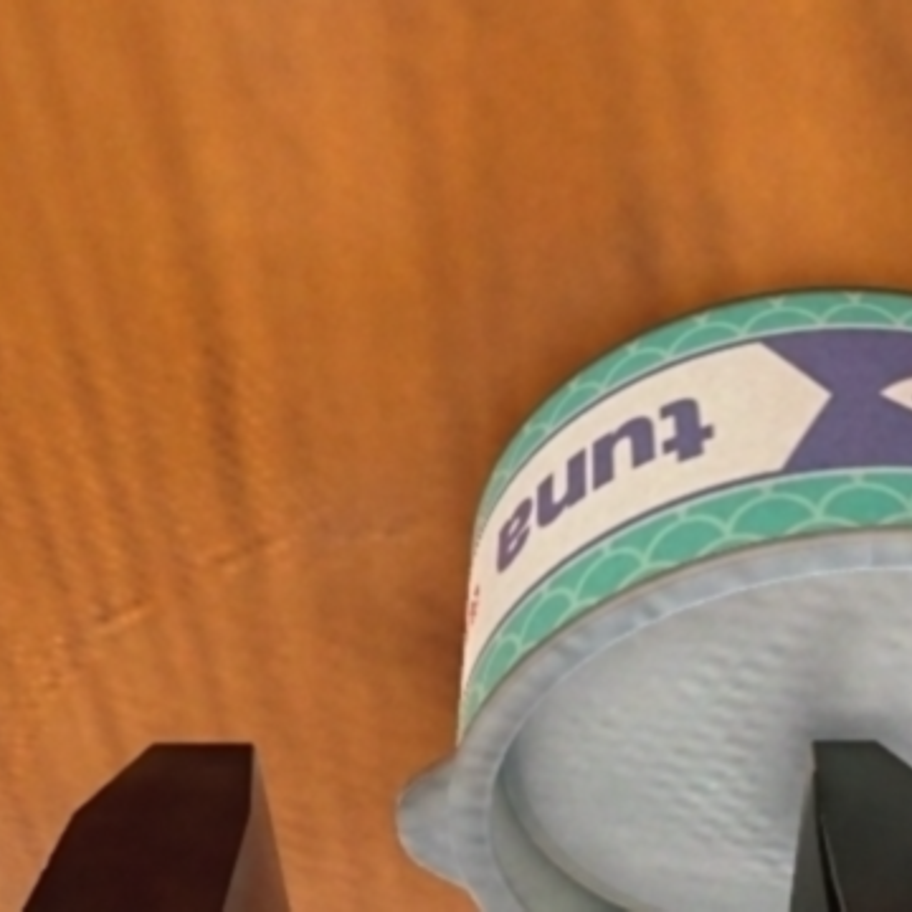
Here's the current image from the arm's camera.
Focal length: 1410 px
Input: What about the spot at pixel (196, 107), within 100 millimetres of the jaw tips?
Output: Yes
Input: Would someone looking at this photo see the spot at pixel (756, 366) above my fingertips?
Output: Yes.
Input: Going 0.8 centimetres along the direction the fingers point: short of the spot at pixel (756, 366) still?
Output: Yes
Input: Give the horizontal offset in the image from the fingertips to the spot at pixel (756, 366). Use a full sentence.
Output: Compared with the fingertips, the spot at pixel (756, 366) sits off to the side by 1.8 centimetres to the right.
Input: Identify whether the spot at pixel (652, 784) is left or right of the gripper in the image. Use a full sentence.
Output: The spot at pixel (652, 784) is positioned to the gripper's right.
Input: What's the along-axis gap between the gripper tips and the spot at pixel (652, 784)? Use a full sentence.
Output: The remaining forward travel before the fingers are even with the spot at pixel (652, 784) is 0.5 centimetres.
